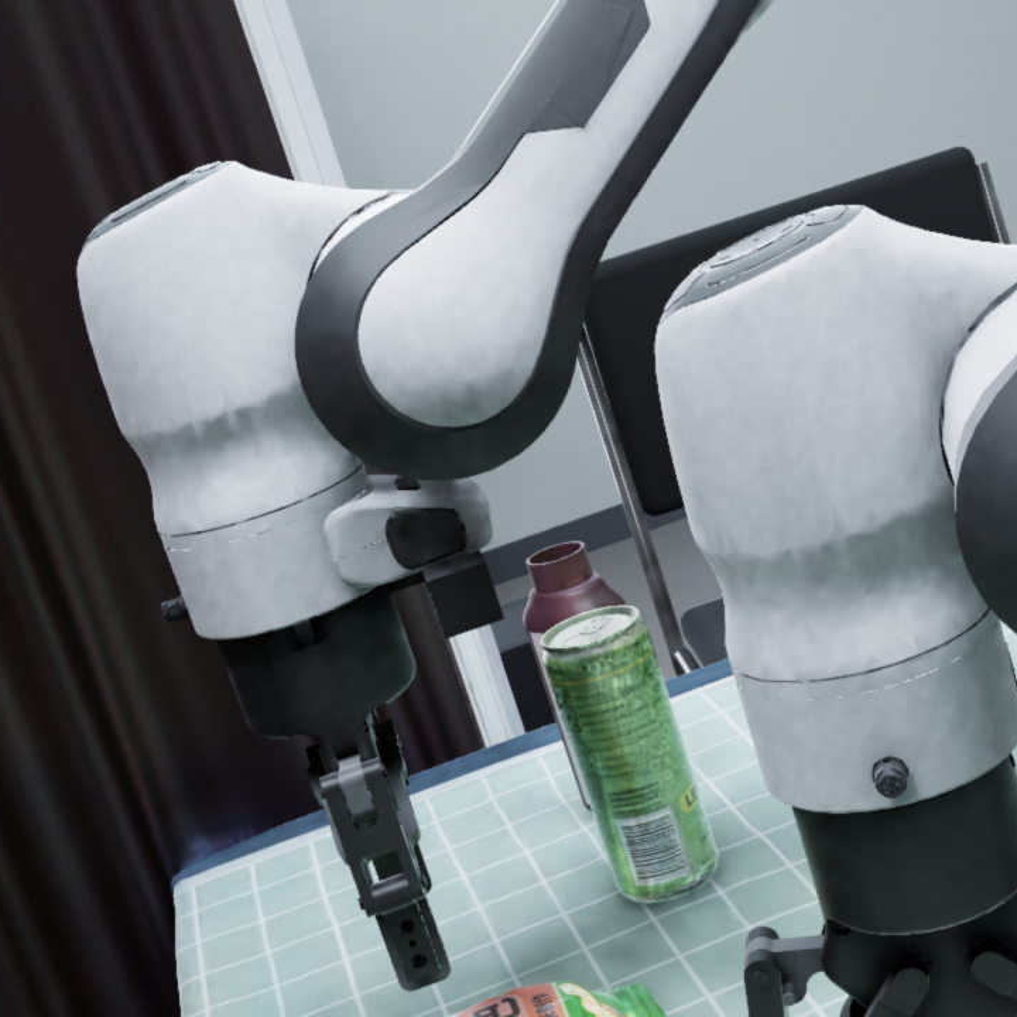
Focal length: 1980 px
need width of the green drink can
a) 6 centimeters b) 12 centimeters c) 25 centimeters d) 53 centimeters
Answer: a)
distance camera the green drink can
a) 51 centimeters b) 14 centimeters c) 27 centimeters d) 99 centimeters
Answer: d)
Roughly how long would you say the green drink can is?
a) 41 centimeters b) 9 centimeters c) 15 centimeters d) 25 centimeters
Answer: c)
